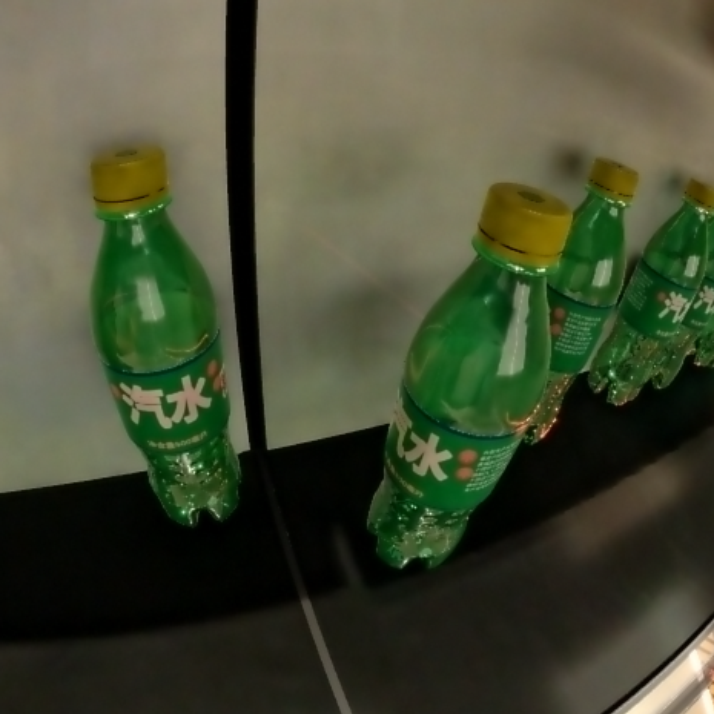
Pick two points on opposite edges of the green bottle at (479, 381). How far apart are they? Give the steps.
True span: about 5.8 cm
Edges: (403, 362), (543, 397)
Apparent span = sqrt((543 - 403)^2 + (397 - 362)^2) = 144 px
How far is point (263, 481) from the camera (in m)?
0.31
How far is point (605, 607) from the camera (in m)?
0.24
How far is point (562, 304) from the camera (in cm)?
25.7
